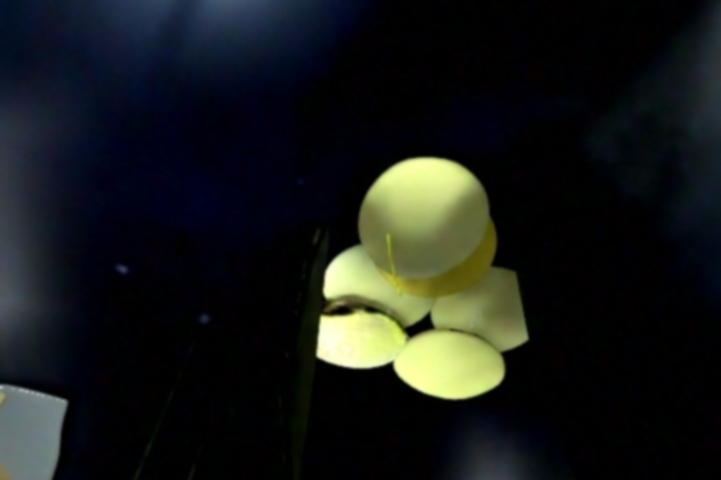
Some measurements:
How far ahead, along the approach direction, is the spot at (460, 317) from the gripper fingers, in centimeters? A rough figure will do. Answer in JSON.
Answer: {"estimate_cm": 1}
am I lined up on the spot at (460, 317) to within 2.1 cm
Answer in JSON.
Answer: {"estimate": false}
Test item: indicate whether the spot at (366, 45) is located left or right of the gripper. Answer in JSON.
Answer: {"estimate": "left"}
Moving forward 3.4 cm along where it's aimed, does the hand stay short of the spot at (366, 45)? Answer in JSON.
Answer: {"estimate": false}
